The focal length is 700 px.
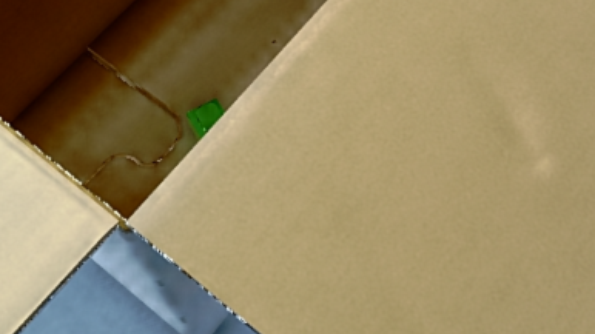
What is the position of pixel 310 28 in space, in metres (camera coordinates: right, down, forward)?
(0.003, -0.031, 0.155)

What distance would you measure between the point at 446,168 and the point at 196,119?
0.18m

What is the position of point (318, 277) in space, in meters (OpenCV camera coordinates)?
(0.004, 0.022, 0.137)

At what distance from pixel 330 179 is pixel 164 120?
197 millimetres

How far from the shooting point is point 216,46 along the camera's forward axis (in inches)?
13.43

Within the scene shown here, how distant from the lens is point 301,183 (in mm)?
143

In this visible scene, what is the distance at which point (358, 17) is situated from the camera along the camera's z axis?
15.7 cm

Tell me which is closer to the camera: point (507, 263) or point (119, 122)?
point (507, 263)

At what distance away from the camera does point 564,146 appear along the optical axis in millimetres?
153

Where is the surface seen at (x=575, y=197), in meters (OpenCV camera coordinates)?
(0.058, 0.006, 0.149)

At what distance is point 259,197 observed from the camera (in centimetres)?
14.1

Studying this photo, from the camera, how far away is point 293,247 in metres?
0.14

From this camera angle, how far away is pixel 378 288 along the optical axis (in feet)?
0.45

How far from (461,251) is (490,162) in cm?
2.1

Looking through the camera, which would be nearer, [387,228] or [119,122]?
[387,228]

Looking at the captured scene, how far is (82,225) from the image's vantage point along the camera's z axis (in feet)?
0.44

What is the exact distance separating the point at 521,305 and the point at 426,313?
0.75 inches

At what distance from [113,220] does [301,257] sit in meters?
0.04

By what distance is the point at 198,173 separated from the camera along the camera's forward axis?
14.1 cm

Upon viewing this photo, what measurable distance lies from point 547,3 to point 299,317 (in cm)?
9.3
